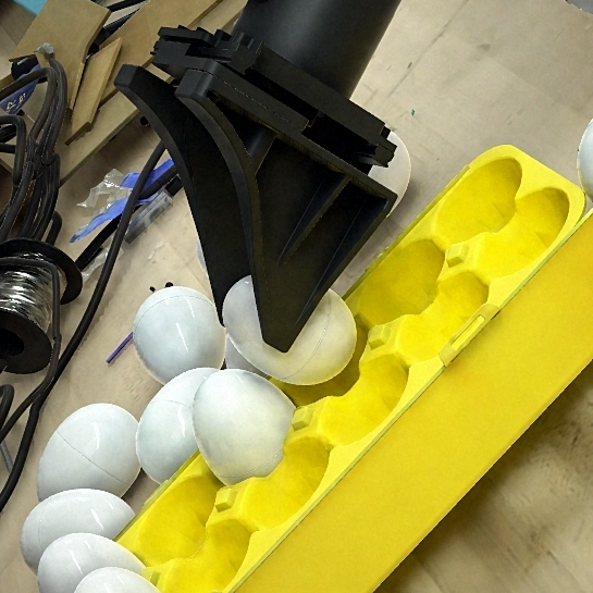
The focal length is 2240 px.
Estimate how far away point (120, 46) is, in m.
1.39
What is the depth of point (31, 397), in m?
1.18
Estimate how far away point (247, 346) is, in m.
0.94
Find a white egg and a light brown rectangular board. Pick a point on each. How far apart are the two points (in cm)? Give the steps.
White egg: at (235, 447), depth ≈ 93.8 cm
Light brown rectangular board: at (96, 70), depth ≈ 139.3 cm
Offset across the image ≈ 21.3 cm
Depth offset = 139.3 - 93.8 = 45.5 cm
Distance = √(offset across the image² + depth offset²) = √(21.3² + 45.5²) = 50.2 cm
